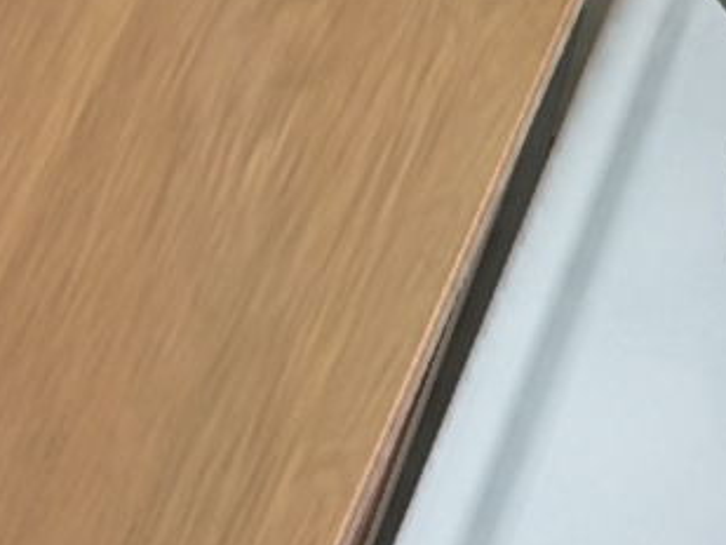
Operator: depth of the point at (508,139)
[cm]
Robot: About 35.3 cm
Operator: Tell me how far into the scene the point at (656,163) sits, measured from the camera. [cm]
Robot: About 37.6 cm
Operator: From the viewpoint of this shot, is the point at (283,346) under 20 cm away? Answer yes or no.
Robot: No
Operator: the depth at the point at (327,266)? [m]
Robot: About 0.346 m
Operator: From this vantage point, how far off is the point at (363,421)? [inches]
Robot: About 13.2 in
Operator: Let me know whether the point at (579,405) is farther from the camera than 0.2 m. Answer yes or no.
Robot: Yes
